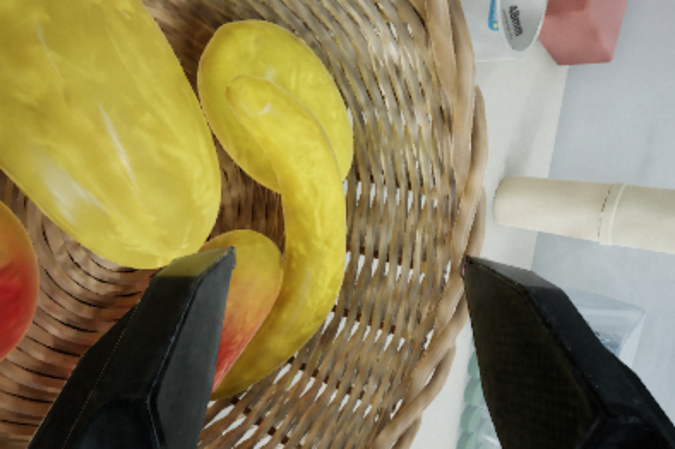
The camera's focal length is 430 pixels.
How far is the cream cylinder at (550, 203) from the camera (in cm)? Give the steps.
Real size: about 5.2 cm
Edge pixels: (546, 232), (555, 178)
Apparent size = sqrt((555 - 546)^2 + (232 - 178)^2) = 55 px
Distance = focal length * real size / apparent size = 430 * 5.2 / 55 = 40.7 cm
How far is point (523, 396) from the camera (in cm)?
7.1
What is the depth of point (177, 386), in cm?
6.1
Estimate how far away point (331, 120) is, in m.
0.154
